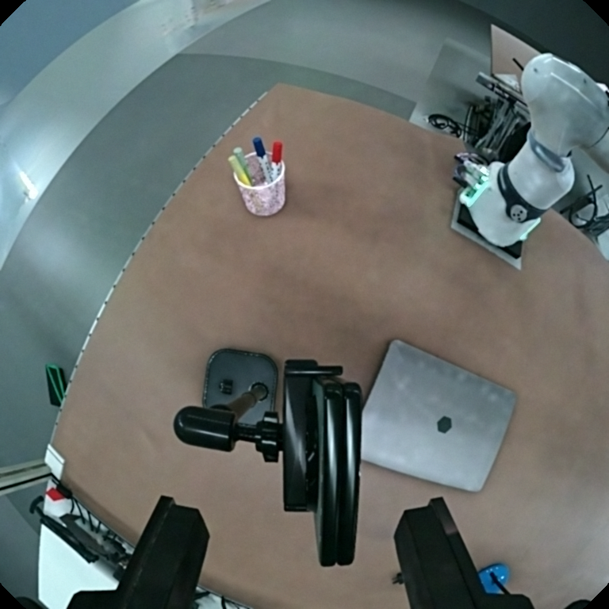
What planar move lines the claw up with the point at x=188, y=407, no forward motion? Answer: Left 0.063 metres, then up 0.005 metres.
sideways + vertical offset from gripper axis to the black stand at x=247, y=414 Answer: Left 0.092 metres, then down 0.178 metres.
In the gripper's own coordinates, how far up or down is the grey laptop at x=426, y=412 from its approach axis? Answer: Down 0.186 metres.
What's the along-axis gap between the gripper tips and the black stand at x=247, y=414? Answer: 0.314 metres.
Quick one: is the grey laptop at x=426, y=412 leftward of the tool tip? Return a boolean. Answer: False
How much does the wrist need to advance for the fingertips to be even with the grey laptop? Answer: 0.315 metres.
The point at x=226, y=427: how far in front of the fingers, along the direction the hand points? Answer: 0.047 metres.
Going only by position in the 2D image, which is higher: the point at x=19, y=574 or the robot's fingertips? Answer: The robot's fingertips.
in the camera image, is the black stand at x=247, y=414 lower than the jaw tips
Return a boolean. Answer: False.
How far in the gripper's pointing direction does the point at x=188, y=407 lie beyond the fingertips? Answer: 0.057 metres.
